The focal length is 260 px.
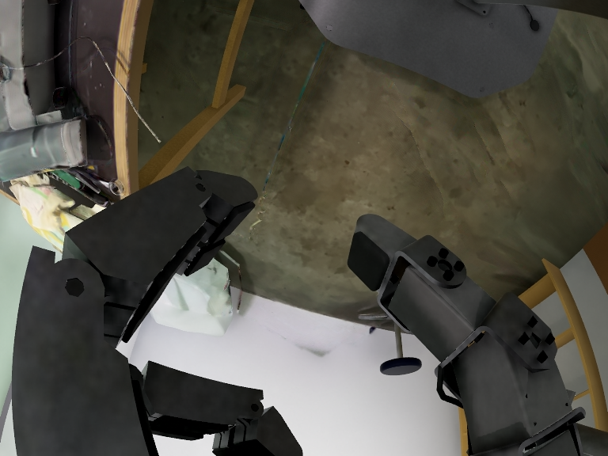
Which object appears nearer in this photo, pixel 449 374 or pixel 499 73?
pixel 449 374

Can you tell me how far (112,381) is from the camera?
0.03 meters

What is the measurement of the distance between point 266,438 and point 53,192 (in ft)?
1.19

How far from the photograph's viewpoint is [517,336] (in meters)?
0.06

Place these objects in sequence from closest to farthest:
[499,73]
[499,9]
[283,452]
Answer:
[283,452] < [499,9] < [499,73]

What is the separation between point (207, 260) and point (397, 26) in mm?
545

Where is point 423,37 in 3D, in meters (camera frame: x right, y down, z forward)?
(0.241, -0.385, 0.399)

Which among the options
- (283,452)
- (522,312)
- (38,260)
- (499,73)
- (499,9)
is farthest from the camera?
(499,73)

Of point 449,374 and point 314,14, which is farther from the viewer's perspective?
point 314,14

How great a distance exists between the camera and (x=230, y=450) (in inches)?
3.77

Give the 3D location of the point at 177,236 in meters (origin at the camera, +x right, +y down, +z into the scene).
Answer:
(-0.033, 0.002, 0.063)

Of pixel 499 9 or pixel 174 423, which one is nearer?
pixel 174 423

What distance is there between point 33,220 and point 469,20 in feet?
2.74

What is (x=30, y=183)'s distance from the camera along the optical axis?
0.23m

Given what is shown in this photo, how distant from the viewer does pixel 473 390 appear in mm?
71

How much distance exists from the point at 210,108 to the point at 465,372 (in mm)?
803

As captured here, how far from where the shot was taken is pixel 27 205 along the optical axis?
0.22 meters

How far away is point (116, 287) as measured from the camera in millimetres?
45

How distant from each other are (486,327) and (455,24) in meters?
0.59

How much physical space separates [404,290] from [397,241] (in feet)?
0.07

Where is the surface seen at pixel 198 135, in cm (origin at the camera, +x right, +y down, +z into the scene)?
(-26.5, -23.1, 59.9)

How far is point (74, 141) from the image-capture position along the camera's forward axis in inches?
7.35

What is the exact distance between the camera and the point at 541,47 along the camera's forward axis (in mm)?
325
